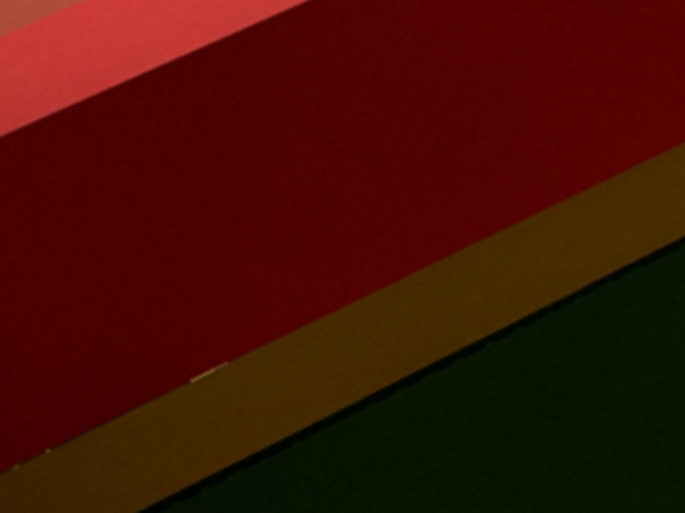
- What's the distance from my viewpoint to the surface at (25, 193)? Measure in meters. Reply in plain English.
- The surface at (25, 193) is at a depth of 3.24 m.
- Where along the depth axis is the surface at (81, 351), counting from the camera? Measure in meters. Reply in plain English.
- The surface at (81, 351) is at a depth of 3.31 m.
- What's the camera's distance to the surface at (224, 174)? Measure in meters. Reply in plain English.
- In camera coordinates, the surface at (224, 174) has a depth of 3.32 m.
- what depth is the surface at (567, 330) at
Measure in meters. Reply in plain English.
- The surface at (567, 330) has a depth from the camera of 3.54 m.
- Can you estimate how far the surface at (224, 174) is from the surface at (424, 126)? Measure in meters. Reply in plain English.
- A string stretched from the surface at (424, 126) to the surface at (224, 174) would measure 0.21 m.
